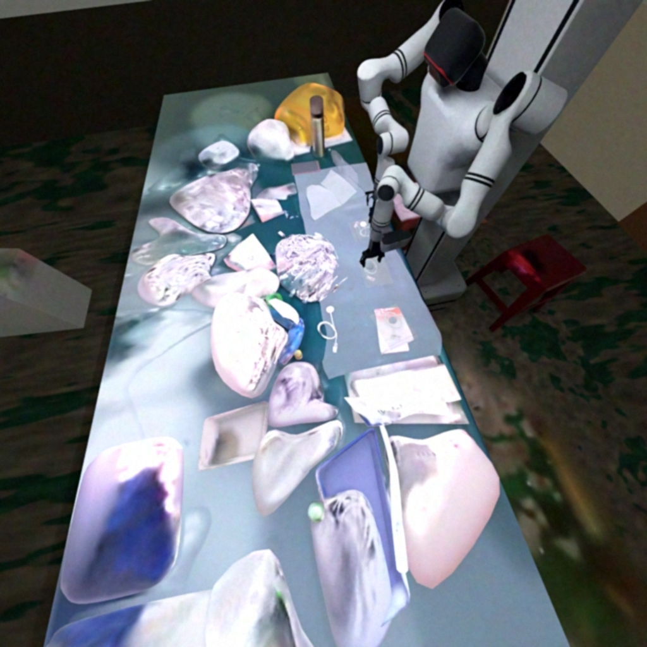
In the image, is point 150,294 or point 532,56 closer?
point 532,56

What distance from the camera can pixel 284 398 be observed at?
27.49 inches

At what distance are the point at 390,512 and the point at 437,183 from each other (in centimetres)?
100.1

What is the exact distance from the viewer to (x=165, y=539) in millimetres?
584

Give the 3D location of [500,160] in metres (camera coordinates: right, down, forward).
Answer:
(0.416, -0.382, 0.537)

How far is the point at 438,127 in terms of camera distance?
26.94 inches

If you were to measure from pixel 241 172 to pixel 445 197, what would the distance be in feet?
3.274

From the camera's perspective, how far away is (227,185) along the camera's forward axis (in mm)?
1135

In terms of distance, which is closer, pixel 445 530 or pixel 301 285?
pixel 445 530

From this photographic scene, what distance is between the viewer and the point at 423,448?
1.981 feet

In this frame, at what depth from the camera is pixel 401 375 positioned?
0.723 metres

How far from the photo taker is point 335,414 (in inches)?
28.03

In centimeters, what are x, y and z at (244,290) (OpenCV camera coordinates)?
(-29.9, -12.5, 86.2)

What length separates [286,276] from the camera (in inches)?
35.32

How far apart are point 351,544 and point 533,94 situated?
1042mm

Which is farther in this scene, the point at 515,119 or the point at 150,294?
the point at 150,294

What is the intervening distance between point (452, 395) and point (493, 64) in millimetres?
979

